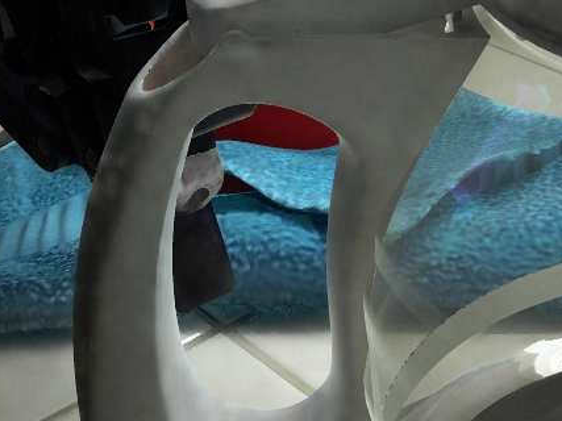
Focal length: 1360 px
[INFO] camera-to-spot at pixel 79,296 distance (centimeters): 26
[INFO] more distant: the spot at pixel 199,187 or the spot at pixel 154,203: spot at pixel 199,187
[INFO] distant one of the spot at pixel 46,117, the spot at pixel 173,108: spot at pixel 46,117
[INFO] the spot at pixel 370,174 camera range (centimeters): 23
[INFO] the spot at pixel 179,161 depth from viewpoint (centimeters): 24
